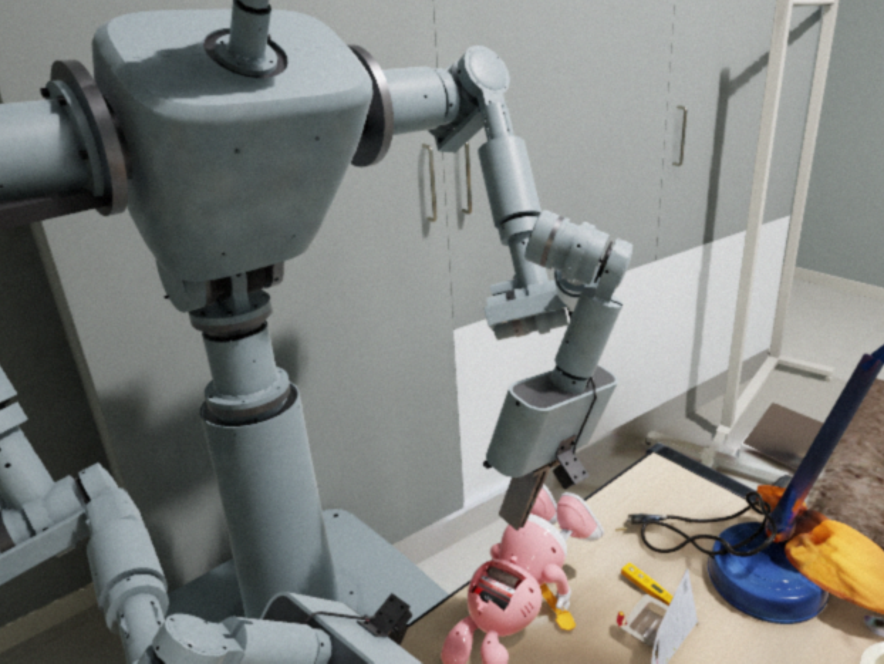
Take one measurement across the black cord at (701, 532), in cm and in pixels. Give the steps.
Actual size ~ 18.0 cm
Opposite edges: (644, 543), (773, 519)
Size in the image = sqrt((773 - 644)**2 + (543 - 519)**2) = 131 px
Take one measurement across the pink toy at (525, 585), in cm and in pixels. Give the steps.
Actual size ~ 12.7 cm
Opposite edges: (479, 565), (569, 604)
Size in the image = sqrt((569 - 479)**2 + (604 - 565)**2) = 98 px
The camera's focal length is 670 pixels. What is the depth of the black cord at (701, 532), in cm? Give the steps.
Distance from the camera = focal length * actual size / size in the image = 670 * 18.0 / 131 = 92.1 cm
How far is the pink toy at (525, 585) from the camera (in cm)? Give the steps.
Distance from the camera = focal length * actual size / size in the image = 670 * 12.7 / 98 = 86.8 cm
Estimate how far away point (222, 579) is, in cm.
145.8
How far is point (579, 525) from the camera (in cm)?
86.0
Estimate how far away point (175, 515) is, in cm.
144.1
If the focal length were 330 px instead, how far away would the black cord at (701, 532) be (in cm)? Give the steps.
Distance from the camera = focal length * actual size / size in the image = 330 * 18.0 / 131 = 45.3 cm
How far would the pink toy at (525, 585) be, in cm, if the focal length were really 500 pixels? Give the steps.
Distance from the camera = focal length * actual size / size in the image = 500 * 12.7 / 98 = 64.8 cm
